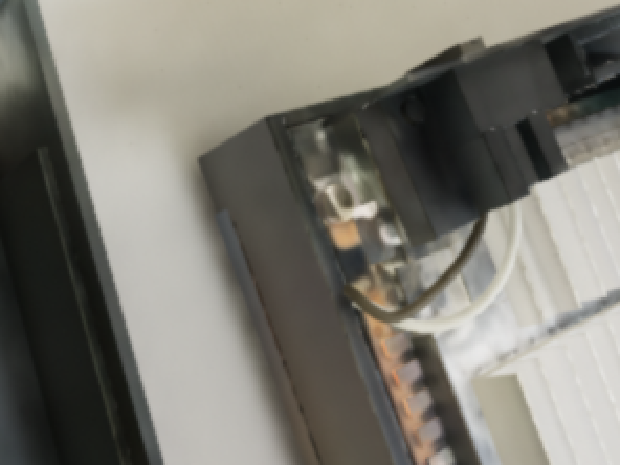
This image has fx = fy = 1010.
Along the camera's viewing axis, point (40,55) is 7.8 inches out.
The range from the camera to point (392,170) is 8.7 inches.
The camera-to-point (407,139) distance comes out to 8.6 inches.
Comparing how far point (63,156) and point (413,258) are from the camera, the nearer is point (63,156).
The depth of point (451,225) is 8.7 inches.
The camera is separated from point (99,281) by 7.7 inches.
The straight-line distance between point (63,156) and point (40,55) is 0.8 inches.
